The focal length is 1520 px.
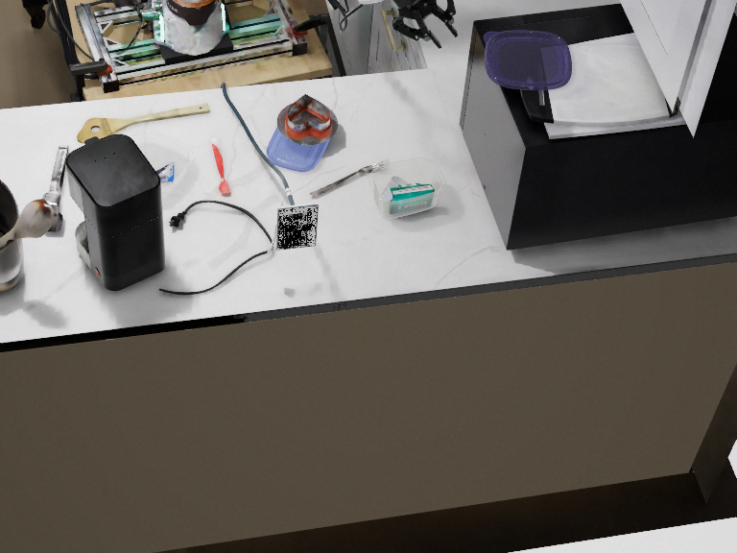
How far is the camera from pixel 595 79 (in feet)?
9.812

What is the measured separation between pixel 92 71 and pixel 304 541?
125.0 cm

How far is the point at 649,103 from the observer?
2949 millimetres

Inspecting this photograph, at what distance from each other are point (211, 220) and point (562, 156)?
2.453 ft

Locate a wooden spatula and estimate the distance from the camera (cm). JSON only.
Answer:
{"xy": [115, 124], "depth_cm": 330.5}

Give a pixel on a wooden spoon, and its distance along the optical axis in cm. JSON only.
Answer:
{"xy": [27, 228], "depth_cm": 286.7}

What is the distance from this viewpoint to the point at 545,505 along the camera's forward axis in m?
3.845

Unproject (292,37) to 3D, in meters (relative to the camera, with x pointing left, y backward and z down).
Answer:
(0.188, -3.748, -0.589)

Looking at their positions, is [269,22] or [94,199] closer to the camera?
[94,199]

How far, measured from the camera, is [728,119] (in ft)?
9.751

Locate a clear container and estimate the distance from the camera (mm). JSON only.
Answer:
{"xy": [419, 173], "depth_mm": 3241}

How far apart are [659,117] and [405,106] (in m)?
0.687

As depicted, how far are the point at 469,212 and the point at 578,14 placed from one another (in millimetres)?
469

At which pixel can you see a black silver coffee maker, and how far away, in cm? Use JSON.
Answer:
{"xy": [130, 219], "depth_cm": 289.1}

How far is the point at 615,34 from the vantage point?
122.58 inches

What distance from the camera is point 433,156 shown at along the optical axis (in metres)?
3.320

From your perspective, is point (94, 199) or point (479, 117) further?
point (479, 117)

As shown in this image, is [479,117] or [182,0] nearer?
[479,117]

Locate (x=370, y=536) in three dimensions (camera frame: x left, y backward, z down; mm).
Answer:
(-6, -3756, 643)

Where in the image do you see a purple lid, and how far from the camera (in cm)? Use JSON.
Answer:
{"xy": [543, 58], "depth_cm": 302.3}

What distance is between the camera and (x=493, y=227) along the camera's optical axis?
320.4 cm

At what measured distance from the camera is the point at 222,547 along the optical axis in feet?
12.169
